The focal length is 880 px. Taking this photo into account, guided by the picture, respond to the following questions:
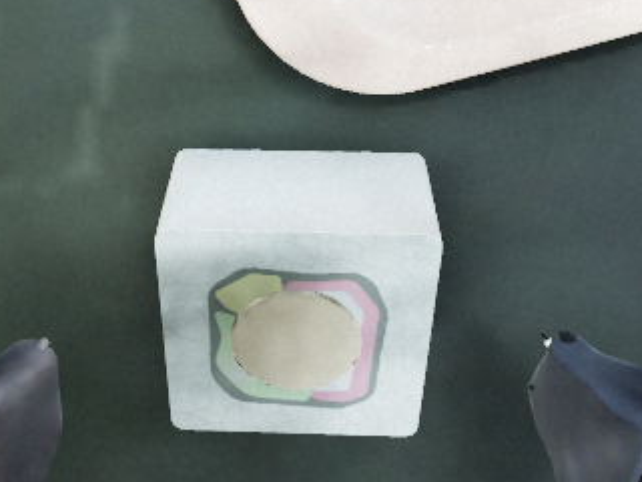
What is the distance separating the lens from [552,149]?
12.9cm

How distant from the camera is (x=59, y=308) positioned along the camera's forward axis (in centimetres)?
14.5

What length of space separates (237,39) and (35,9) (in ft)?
0.090

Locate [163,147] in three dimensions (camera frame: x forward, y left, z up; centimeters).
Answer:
(12.8, 2.3, 1.4)

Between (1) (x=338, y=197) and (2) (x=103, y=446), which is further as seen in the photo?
(2) (x=103, y=446)

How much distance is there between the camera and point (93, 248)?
0.453ft

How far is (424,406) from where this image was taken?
6.24 inches

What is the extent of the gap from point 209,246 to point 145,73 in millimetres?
28

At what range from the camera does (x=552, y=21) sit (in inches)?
4.16

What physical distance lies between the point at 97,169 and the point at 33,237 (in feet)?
0.057

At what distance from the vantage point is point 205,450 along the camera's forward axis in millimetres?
165

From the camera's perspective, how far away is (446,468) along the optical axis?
168mm

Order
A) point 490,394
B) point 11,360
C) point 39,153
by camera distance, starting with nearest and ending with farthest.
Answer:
point 11,360, point 39,153, point 490,394

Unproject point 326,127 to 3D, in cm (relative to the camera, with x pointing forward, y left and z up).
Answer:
(12.6, -0.1, 1.6)

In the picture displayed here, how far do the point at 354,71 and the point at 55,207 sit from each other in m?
0.054

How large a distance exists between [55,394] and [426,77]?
0.062 m

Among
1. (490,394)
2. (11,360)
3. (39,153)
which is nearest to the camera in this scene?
(11,360)

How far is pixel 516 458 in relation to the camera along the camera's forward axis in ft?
0.546

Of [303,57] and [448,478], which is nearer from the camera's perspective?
[303,57]

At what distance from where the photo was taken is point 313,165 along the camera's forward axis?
0.409 ft

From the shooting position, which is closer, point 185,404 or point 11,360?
point 11,360

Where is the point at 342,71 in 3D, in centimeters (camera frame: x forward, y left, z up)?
(10.9, -0.3, 2.1)

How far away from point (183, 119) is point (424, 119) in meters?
0.034
